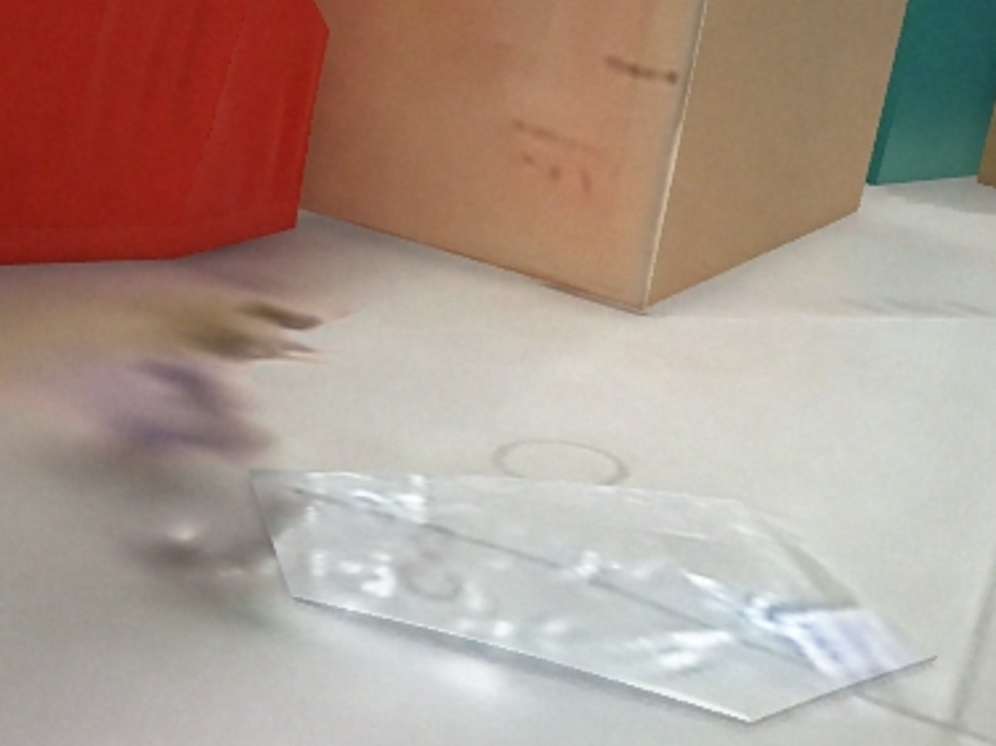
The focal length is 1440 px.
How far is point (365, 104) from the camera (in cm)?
105.7
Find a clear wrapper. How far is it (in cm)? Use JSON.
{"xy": [612, 617], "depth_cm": 59.3}
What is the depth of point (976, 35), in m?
1.748
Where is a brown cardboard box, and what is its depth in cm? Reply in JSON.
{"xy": [590, 22], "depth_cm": 99.0}
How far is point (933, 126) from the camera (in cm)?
173.9
